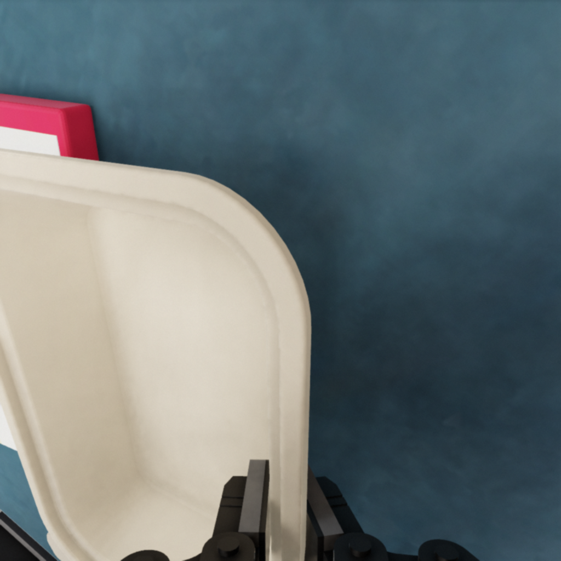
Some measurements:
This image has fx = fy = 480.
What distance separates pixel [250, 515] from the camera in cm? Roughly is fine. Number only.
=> 12
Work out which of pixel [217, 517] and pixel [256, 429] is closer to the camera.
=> pixel [217, 517]
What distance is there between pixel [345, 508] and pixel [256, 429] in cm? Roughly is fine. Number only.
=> 5
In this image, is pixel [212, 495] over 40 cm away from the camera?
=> no
